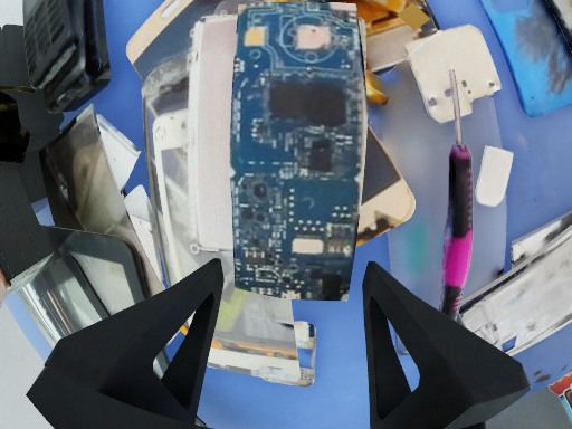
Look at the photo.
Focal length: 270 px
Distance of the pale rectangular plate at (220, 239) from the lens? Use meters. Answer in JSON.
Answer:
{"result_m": 0.109}
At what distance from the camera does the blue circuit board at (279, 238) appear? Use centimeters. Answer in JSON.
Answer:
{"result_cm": 10.4}
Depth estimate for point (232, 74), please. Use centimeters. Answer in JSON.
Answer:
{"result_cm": 9.4}
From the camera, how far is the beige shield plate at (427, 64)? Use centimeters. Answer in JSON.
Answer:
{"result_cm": 9.7}
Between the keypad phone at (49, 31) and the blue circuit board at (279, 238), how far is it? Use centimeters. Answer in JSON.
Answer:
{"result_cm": 17.0}
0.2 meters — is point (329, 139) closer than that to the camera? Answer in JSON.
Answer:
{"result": true}
